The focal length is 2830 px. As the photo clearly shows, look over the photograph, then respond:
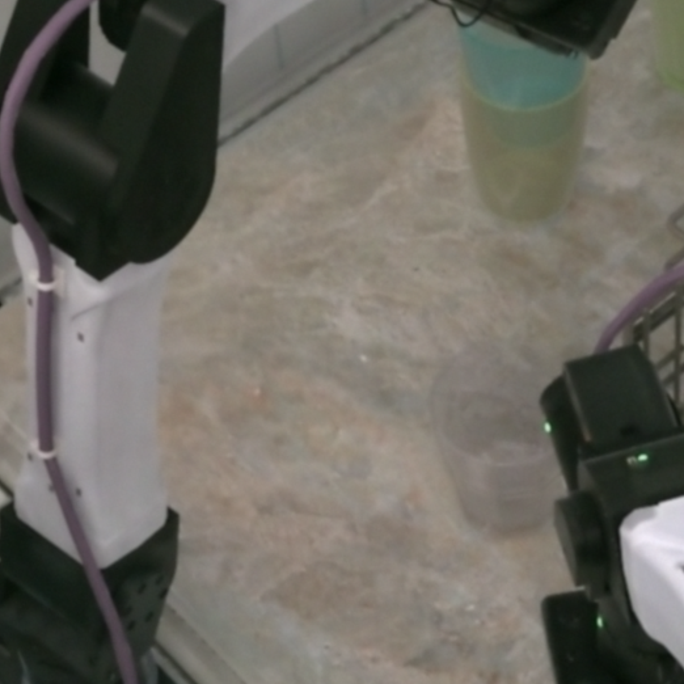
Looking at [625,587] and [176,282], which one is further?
[176,282]

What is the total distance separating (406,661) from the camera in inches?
59.97

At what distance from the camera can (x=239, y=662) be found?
1543 mm

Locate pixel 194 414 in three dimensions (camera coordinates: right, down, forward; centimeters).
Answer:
(-8.5, 4.2, 163.2)

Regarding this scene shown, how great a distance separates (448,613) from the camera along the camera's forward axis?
1539 mm

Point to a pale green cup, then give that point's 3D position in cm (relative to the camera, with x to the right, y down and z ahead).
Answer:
(527, 189), at (10.8, -8.9, 165.8)

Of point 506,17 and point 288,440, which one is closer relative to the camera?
point 506,17

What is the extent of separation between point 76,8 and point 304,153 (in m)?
0.559

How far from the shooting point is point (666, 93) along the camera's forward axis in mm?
1749

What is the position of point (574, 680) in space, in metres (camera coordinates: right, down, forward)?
(0.109, 0.159, 1.326)

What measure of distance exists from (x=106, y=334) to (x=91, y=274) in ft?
0.161

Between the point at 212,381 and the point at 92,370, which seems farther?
the point at 212,381

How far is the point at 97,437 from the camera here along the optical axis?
4.360 feet

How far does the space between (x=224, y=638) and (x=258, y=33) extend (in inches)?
16.24

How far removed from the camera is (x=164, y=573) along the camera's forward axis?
4.639ft

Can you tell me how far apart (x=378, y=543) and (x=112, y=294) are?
0.359 m

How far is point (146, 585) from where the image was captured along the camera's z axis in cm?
140.5

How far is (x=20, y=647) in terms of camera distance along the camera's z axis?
1.458m
